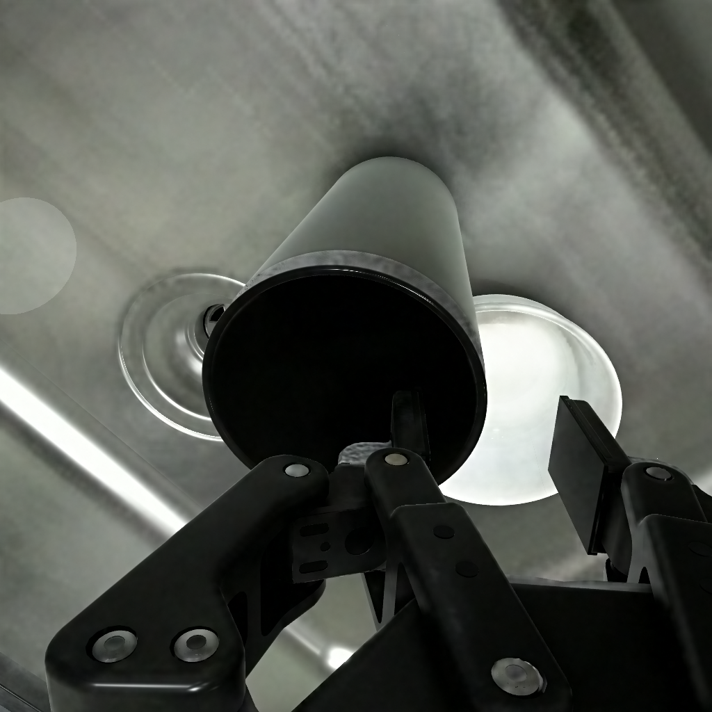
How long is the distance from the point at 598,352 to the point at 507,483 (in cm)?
9.5

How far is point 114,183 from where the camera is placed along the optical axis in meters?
0.340

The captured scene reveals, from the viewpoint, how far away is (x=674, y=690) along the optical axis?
3.09 inches

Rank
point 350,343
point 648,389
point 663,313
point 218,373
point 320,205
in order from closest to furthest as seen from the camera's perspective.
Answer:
point 218,373 → point 320,205 → point 350,343 → point 663,313 → point 648,389

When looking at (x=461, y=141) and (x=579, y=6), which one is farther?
(x=461, y=141)

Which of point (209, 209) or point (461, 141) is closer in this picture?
point (461, 141)

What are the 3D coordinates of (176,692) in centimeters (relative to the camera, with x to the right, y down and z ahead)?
(-2.1, 3.9, 7.4)

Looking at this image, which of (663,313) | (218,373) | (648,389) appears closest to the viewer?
(218,373)

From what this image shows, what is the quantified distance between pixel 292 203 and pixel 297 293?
0.250ft

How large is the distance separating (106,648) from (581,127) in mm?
294

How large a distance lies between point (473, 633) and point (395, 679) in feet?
0.037

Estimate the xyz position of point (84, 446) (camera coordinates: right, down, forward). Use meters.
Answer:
(-0.174, 0.058, 0.416)

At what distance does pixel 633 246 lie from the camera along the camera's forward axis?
1.058 ft

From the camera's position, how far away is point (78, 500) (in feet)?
1.333

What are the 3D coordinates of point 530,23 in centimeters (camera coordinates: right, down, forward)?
(7.5, -14.4, 28.0)

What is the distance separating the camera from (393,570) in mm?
103

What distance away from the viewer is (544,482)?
34.4cm

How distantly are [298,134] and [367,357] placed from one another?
4.68 inches

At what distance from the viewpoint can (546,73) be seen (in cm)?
28.9

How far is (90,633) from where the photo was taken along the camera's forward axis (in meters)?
0.080

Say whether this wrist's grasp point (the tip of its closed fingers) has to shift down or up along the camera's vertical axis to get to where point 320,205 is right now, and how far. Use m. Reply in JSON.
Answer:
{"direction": "up", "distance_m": 0.078}

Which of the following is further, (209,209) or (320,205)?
(209,209)

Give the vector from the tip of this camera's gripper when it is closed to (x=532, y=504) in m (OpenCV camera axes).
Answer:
(0.077, 0.075, 0.236)

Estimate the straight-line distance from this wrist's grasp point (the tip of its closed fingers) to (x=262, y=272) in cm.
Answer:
7.7

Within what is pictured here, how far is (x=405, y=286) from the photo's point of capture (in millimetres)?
172

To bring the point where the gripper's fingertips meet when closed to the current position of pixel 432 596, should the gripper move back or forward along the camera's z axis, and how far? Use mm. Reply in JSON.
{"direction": "back", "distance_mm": 88}

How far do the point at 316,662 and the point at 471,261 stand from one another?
32.3 cm
